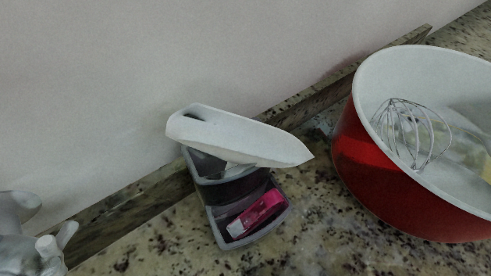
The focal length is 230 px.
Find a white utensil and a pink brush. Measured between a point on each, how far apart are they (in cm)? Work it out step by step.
White utensil: at (183, 127), depth ≈ 17.2 cm
Pink brush: at (254, 213), depth ≈ 27.3 cm
Offset across the image ≈ 11.0 cm
Depth offset = 27.3 - 17.2 = 10.1 cm
Straight-line distance = sqrt(offset across the image^2 + depth offset^2) = sqrt(11.0^2 + 10.1^2) = 14.9 cm
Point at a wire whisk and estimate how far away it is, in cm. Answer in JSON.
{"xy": [420, 171], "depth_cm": 35.2}
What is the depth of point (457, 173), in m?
0.405
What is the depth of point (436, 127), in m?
0.428
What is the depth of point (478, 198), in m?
0.380
